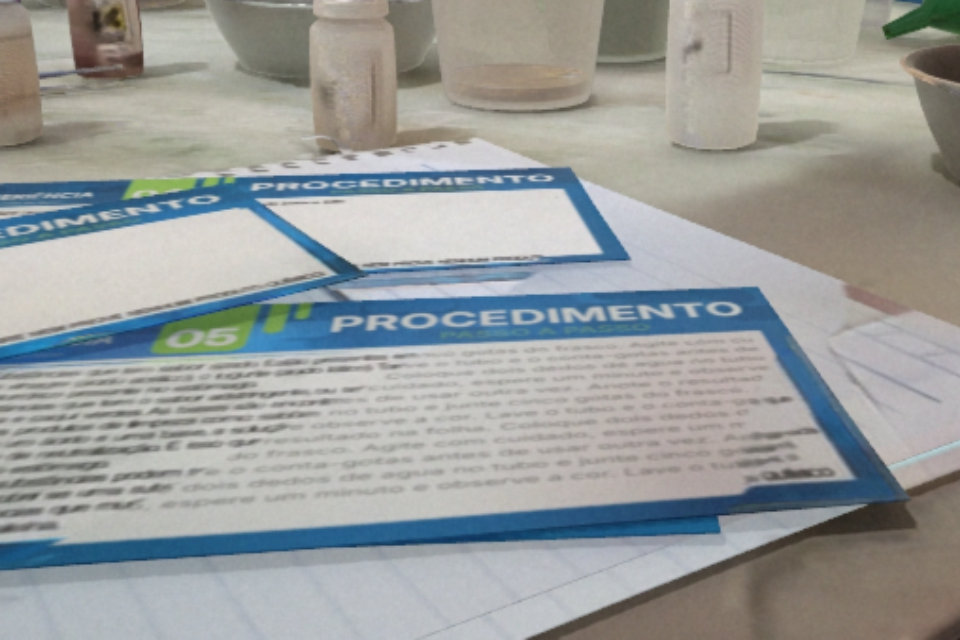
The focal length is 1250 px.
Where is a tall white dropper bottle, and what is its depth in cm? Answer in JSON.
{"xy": [710, 48], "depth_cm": 33.3}
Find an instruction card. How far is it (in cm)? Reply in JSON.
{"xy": [168, 259], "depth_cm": 22.3}
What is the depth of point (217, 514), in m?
0.15
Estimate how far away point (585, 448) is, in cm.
16.5
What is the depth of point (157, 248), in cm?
23.0
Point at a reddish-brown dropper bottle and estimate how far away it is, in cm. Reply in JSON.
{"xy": [102, 12], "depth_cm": 40.6}
